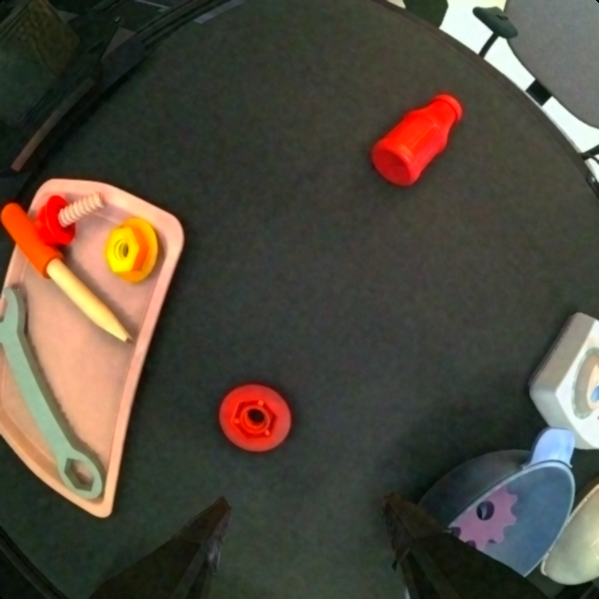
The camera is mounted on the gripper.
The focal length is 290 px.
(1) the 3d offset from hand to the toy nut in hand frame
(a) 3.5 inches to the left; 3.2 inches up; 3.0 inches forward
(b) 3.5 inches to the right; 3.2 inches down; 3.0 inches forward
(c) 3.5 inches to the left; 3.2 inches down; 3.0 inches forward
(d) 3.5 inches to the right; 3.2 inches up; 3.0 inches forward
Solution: (a) 3.5 inches to the left; 3.2 inches up; 3.0 inches forward
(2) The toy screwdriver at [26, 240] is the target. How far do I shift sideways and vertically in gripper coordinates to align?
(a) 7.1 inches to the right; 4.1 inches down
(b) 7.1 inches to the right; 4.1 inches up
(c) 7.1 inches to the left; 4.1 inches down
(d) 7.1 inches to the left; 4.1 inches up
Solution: (d) 7.1 inches to the left; 4.1 inches up
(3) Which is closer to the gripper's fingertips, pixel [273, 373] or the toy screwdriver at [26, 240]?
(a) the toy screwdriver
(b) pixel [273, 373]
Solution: (b) pixel [273, 373]
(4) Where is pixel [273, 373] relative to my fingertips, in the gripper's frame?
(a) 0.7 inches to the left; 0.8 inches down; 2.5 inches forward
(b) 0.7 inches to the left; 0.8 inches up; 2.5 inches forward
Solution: (b) 0.7 inches to the left; 0.8 inches up; 2.5 inches forward
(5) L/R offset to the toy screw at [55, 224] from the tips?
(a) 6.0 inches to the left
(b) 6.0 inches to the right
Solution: (a) 6.0 inches to the left
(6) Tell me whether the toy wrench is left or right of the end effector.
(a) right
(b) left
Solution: (b) left
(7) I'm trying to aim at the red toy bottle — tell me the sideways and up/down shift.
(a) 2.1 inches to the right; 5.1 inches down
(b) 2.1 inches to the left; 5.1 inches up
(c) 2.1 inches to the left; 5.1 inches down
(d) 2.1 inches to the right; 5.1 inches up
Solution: (d) 2.1 inches to the right; 5.1 inches up
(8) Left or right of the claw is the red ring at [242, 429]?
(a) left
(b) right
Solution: (a) left
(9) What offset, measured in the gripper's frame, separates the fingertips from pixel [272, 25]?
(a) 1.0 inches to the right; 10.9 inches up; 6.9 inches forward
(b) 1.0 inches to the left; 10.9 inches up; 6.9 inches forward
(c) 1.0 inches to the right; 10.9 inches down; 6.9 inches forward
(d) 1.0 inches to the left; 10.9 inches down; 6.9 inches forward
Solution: (b) 1.0 inches to the left; 10.9 inches up; 6.9 inches forward
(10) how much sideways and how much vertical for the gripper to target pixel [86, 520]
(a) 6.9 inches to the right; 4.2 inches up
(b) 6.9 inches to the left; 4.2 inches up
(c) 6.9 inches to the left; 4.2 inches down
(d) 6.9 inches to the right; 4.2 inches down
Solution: (c) 6.9 inches to the left; 4.2 inches down
